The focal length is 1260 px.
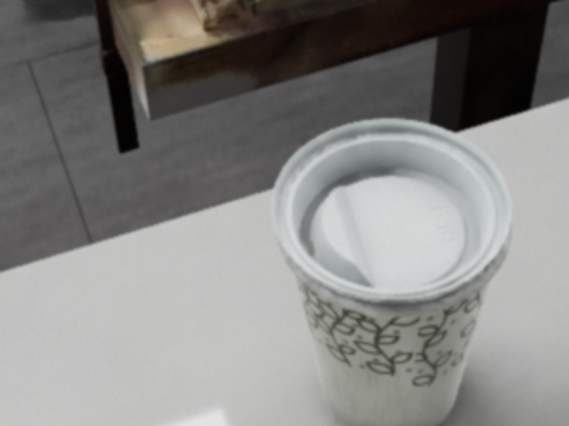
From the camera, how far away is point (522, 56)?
1049 millimetres

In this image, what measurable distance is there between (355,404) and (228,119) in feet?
4.550

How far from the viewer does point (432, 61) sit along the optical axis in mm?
1962

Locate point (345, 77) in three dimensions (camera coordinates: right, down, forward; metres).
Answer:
(0.095, -0.211, 1.947)

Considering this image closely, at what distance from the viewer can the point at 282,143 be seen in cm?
185.9

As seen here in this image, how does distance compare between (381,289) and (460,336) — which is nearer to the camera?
(381,289)

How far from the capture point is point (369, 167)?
1.705ft

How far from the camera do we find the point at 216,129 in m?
1.884

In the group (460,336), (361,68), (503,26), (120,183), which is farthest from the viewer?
(361,68)

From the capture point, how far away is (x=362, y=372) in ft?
1.663

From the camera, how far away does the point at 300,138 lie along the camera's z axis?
186.4cm

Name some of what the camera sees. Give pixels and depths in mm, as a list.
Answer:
- lid [416,197]: 507 mm

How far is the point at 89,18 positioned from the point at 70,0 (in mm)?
60

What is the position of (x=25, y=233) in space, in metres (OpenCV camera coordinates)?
(-0.363, 0.029, 1.765)

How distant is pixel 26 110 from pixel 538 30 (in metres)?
1.082

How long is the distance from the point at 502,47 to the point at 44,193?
949mm

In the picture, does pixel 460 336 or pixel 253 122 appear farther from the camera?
pixel 253 122

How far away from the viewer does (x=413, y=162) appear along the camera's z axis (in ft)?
1.694
